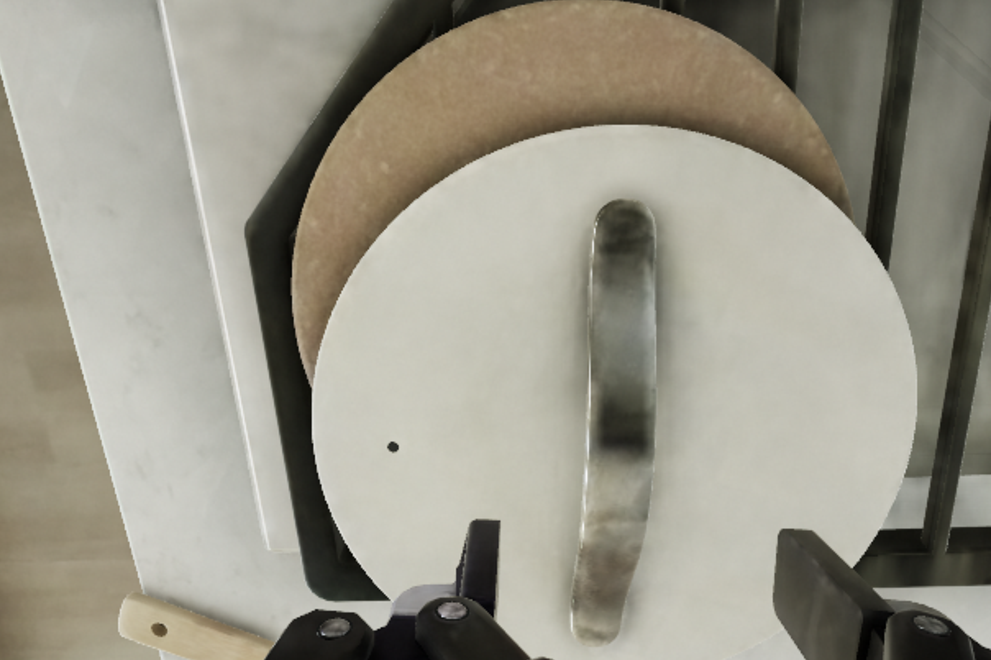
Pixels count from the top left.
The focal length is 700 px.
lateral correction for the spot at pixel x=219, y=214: left
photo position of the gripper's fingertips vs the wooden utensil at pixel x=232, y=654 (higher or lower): higher
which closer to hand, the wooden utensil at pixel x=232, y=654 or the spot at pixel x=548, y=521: spot at pixel x=548, y=521
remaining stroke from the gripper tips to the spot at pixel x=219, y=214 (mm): 128
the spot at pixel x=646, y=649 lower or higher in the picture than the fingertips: lower
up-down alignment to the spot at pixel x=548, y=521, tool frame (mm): down by 27
